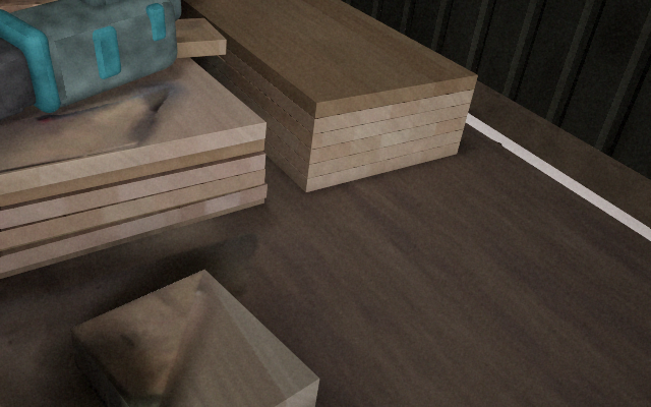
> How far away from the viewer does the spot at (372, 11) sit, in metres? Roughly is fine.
1.73 metres
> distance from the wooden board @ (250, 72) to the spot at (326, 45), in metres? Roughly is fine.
0.11 metres
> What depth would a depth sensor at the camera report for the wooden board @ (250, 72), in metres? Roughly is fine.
0.78 metres
